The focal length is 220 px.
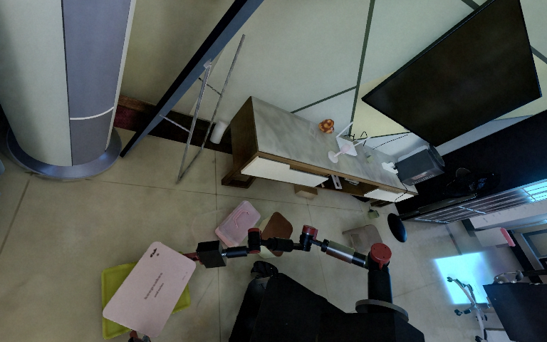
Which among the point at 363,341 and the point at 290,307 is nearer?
the point at 363,341

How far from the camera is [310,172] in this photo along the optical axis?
145.1cm

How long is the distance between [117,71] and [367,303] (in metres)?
1.100

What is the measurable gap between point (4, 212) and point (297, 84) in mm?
1400

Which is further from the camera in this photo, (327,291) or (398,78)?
(327,291)

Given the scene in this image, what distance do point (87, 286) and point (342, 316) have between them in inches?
38.15

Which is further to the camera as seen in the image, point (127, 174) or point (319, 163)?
point (319, 163)

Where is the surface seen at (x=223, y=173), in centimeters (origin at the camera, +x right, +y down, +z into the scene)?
(-33.4, 1.7, 146.5)

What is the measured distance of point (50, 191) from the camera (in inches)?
35.87

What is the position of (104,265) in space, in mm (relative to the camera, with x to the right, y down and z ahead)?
(-697, 389, 907)

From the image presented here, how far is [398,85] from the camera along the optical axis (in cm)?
129.3

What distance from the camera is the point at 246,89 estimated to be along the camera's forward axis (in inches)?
50.46

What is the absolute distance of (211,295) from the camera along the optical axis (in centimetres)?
109.6

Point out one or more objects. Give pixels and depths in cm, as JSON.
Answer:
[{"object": "white cabinet drawer", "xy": [284, 170], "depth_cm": 133.9}, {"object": "pink box lid", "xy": [143, 287], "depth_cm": 76.5}, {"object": "router", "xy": [352, 152], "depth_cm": 170.5}]

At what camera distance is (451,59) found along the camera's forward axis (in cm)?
118.0

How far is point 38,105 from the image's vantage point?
0.645 meters

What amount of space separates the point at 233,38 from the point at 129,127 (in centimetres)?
75.3

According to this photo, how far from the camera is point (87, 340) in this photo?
2.588 feet
